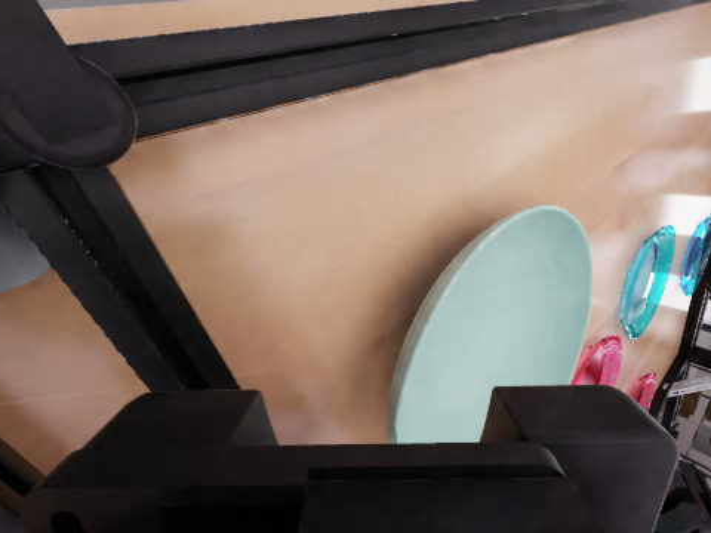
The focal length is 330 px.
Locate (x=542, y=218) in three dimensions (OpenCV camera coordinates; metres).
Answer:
(0.111, -0.028, 0.187)

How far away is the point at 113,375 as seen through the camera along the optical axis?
0.11 metres

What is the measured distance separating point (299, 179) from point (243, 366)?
2.98 inches

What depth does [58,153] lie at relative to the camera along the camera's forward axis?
0.216 ft

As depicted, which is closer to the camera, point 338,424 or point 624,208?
point 338,424

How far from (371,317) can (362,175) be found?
0.07 meters

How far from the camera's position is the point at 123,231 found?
0.09 meters

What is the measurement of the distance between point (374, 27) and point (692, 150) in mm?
559

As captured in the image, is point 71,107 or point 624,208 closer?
point 71,107

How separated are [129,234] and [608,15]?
267 mm

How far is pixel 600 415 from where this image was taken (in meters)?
0.04

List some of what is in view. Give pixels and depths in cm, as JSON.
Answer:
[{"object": "teal clear plate", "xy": [649, 286], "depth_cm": 44.7}]

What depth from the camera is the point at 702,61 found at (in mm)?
359

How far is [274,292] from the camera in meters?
0.13

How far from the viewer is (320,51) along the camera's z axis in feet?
0.35

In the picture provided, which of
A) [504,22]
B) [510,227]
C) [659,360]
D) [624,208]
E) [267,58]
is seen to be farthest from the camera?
[659,360]

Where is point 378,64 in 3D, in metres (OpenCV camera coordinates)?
(0.008, -0.068, 0.111)

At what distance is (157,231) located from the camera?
106 mm
